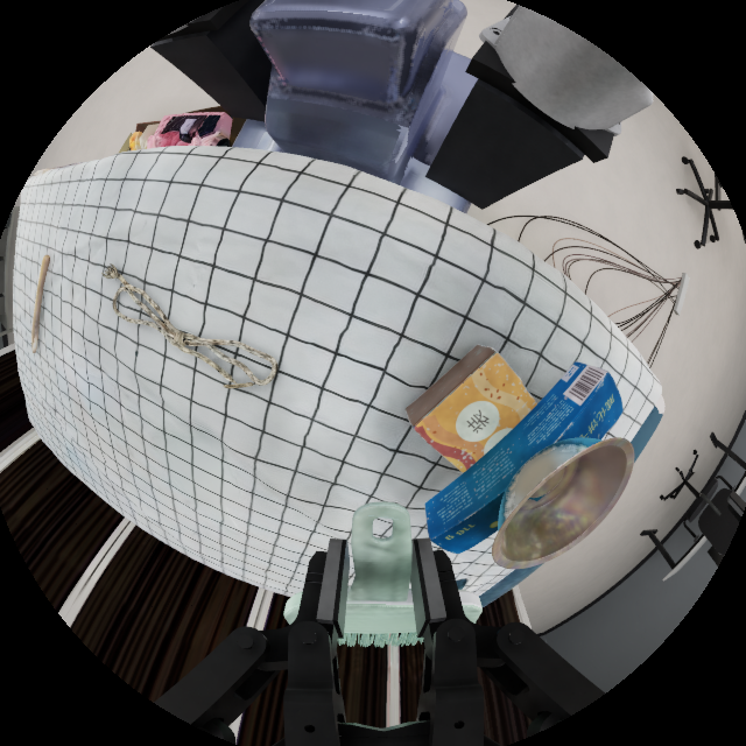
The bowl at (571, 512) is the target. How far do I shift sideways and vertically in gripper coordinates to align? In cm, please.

You'd move 17.5 centimetres right and 7.4 centimetres down.

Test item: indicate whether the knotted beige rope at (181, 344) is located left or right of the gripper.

Pretty sure it's left.

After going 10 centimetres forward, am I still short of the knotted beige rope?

yes

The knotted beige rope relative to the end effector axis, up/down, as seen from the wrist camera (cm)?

5.5 centimetres up relative to the gripper axis.

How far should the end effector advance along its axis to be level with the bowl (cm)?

6.7 centimetres more.

